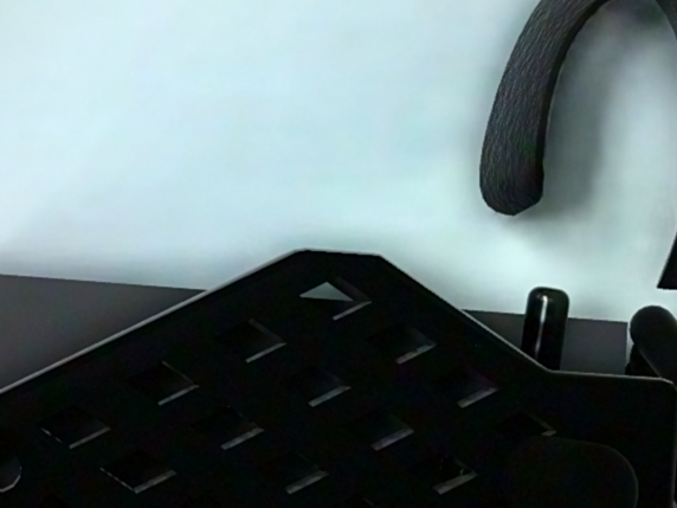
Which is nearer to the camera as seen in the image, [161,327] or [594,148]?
[161,327]

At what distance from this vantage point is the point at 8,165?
0.301m

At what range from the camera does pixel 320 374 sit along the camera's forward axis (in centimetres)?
29.1

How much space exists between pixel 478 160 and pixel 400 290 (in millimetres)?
32

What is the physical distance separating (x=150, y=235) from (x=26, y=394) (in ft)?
0.110

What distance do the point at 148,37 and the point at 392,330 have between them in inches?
1.89

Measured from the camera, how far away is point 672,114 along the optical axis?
0.312 metres

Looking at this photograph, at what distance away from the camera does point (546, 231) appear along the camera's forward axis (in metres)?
0.309

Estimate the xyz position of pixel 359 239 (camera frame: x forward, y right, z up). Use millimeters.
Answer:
(306, 3, 2)

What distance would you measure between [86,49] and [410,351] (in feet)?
0.180

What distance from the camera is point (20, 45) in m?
0.302

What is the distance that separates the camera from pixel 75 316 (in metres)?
0.287

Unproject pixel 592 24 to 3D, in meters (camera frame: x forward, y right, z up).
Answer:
(0.311, 0.032, 0.029)

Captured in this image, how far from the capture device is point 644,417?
0.286 meters

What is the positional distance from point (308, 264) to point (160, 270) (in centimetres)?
2.8

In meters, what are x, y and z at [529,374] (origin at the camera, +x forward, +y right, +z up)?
(0.284, 0.022, -0.014)

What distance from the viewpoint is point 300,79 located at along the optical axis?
30.6 cm

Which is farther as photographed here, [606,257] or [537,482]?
[606,257]

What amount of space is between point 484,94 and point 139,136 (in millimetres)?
44

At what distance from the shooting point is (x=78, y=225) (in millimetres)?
302
